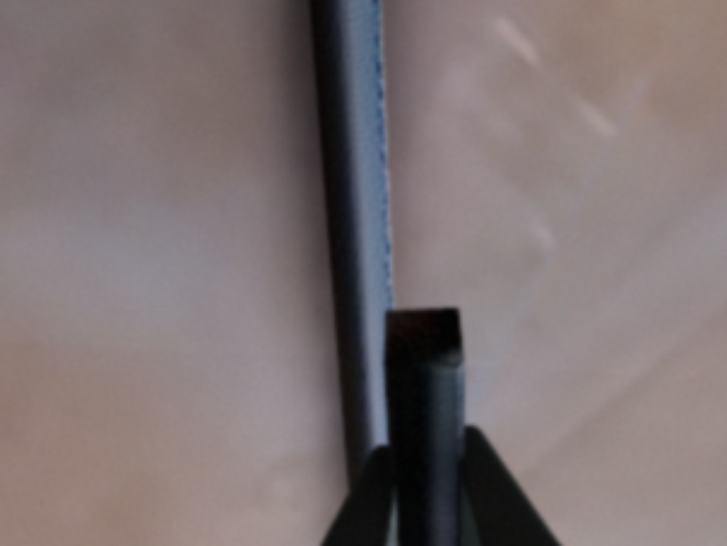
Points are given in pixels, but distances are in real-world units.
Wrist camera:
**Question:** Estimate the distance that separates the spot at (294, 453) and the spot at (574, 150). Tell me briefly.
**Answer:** Approximately 0.095 meters.

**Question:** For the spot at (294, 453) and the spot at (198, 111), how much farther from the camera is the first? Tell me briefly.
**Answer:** Something like 0.043 meters.

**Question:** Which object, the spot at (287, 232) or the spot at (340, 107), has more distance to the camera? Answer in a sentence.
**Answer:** The spot at (287, 232) is further.

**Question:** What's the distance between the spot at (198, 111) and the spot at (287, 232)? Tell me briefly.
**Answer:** Roughly 0.030 meters in a straight line.

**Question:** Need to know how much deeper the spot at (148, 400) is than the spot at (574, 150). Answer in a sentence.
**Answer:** The gap is 0.035 meters.

